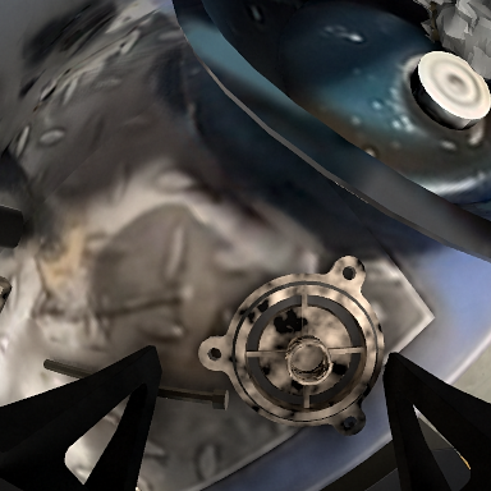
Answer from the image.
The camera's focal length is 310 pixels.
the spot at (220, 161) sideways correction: 2.4 cm to the left
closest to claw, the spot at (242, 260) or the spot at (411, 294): The spot at (242, 260)
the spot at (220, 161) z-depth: 13.4 cm
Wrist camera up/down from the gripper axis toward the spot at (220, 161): Up
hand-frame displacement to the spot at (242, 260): 1.3 cm to the left, 2.8 cm up, 3.3 cm forward
